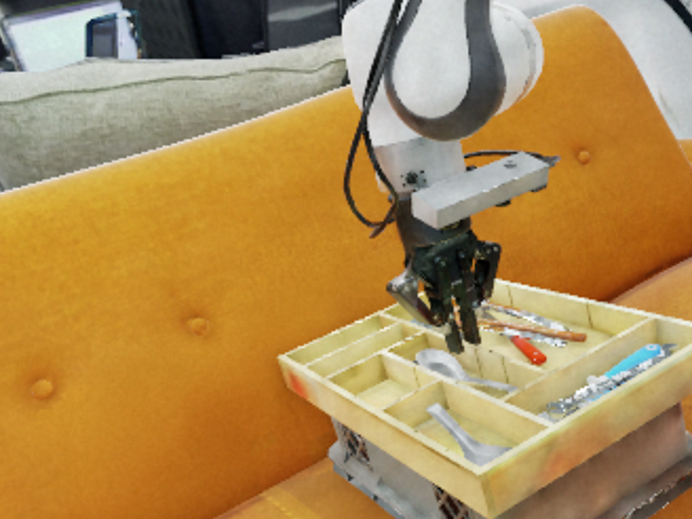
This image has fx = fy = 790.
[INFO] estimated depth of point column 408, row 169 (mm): 742
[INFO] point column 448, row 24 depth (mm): 598
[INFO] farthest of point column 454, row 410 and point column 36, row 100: point column 36, row 100
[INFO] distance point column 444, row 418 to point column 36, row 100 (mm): 886
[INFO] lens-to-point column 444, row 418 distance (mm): 770
